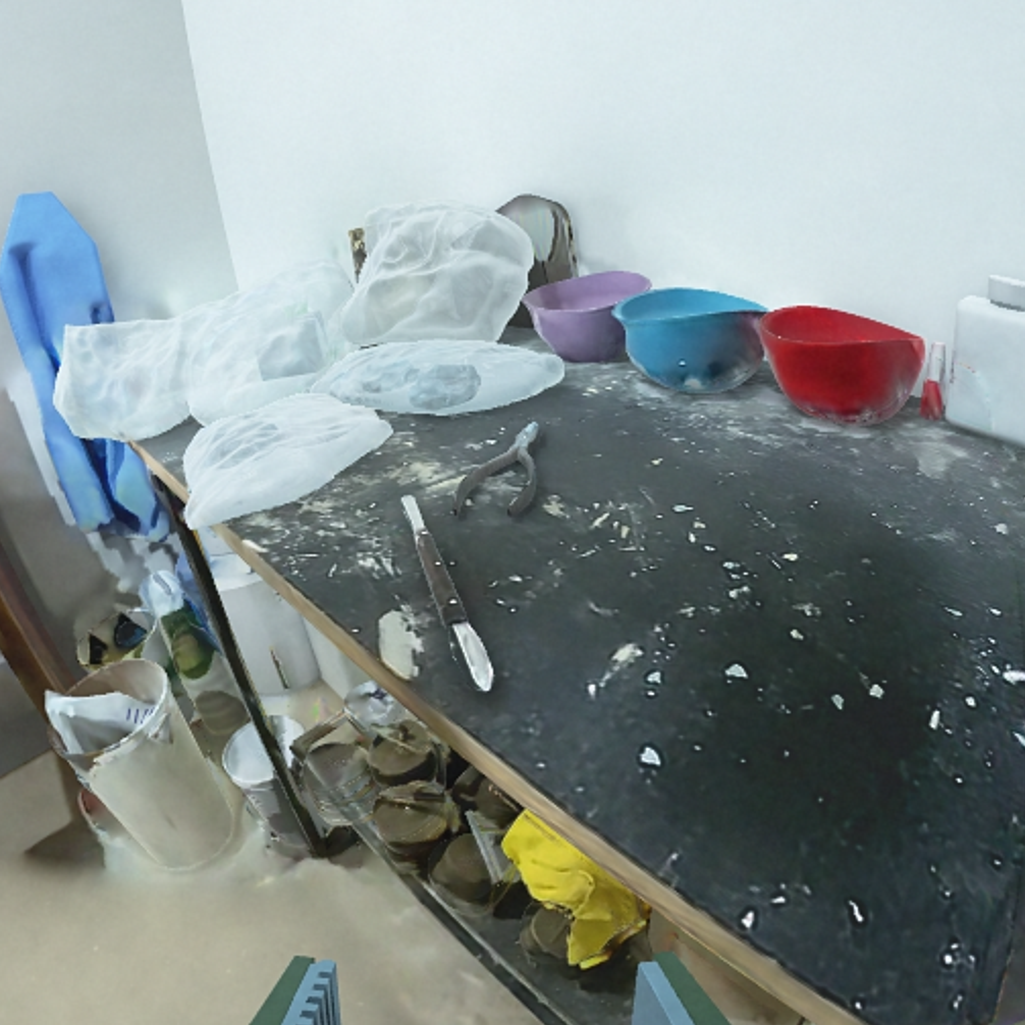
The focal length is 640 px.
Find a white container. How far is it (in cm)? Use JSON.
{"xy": [985, 396], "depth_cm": 34.5}
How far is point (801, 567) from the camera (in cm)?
27.0
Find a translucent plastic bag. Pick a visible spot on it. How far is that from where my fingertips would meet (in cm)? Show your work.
Where the fingertips would meet: at (484, 1022), depth ~ 8.9 cm
Translucent plastic bag: at (278, 439), depth ~ 43.0 cm
Forward = object depth - fingertip depth = 43.0 - 8.9 = 34.1 cm
Right of the fingertips ~ -13.5 cm
Down from the fingertips ~ -17.2 cm
Total distance = sqrt(forward**2 + right**2 + down**2) = sqrt(34.1**2 + (-13.5)**2 + (-17.2)**2) = 40.5 cm
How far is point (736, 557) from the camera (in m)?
0.285
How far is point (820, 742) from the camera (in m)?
0.187
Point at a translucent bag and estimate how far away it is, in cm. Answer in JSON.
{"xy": [435, 243], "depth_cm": 55.2}
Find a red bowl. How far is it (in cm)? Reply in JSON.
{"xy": [834, 380], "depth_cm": 36.4}
